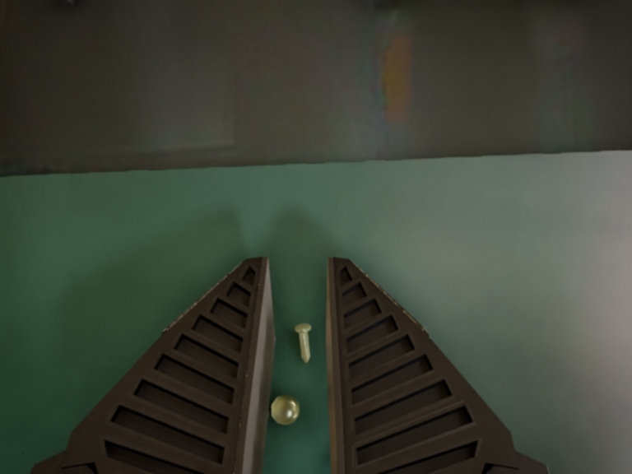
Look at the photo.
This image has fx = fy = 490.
- What's the spatial distance between the point at [446, 313] and the screw seen at [304, 327]? A rough figure will do.
- around 0.04 metres
- Distance of the point at [7, 295] relative to the point at [91, 184]? A rough figure will do.
- around 0.04 metres
- How far does the screw seen at [304, 327] lie from the point of view of this shot? A rough figure will do.
- around 0.13 metres
- Going by depth from the camera, is the point at [200, 471] the nearer one relative to the point at [517, 278]?
- yep
- How far are the point at [533, 287] and the point at [200, 471] from each other? A rough figure will do.
- around 0.10 metres
- Tell me the distance between the camera and the point at [533, 287]. A rough figure will do.
- around 0.13 metres
- What's the camera depth reading for the point at [91, 184]? A rough figure will do.
- around 0.13 metres
